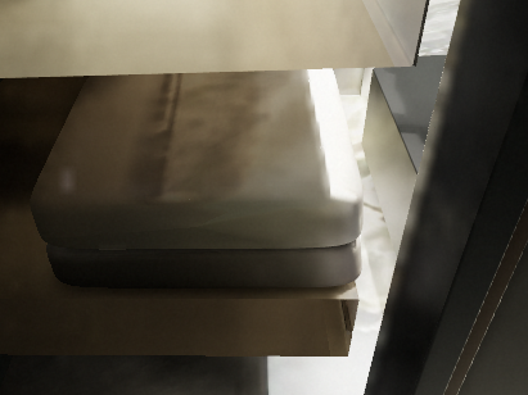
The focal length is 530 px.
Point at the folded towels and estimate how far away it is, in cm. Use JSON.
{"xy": [283, 275], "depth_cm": 53.5}
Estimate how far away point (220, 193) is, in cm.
47.9
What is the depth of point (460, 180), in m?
0.356
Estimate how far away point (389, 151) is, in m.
1.098
